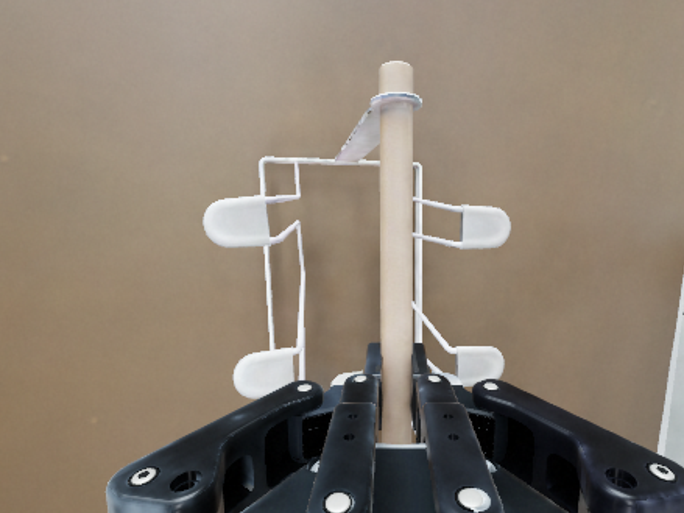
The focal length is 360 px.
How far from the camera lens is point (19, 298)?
31.2cm

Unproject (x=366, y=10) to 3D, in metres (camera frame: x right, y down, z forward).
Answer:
(0.026, -0.218, 0.325)

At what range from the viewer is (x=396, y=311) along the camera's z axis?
0.465ft

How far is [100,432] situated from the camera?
13.00 inches

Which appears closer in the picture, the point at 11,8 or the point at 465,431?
the point at 465,431

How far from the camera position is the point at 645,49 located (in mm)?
367

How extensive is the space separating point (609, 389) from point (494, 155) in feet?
1.08

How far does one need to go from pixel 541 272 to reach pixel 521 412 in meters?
0.33

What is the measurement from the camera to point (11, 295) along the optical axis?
31.1 centimetres

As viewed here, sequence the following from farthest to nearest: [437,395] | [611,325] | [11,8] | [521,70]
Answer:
[611,325]
[521,70]
[11,8]
[437,395]

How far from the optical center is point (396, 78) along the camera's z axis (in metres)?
0.13

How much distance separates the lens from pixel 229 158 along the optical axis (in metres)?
0.32

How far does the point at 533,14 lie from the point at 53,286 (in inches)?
19.45

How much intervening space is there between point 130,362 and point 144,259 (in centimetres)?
8.8

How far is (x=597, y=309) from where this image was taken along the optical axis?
391 millimetres

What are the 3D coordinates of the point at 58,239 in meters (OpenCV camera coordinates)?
(-0.212, -0.012, 0.312)

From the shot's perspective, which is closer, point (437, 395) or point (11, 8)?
point (437, 395)

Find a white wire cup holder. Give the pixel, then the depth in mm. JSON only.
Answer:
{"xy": [398, 304], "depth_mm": 141}
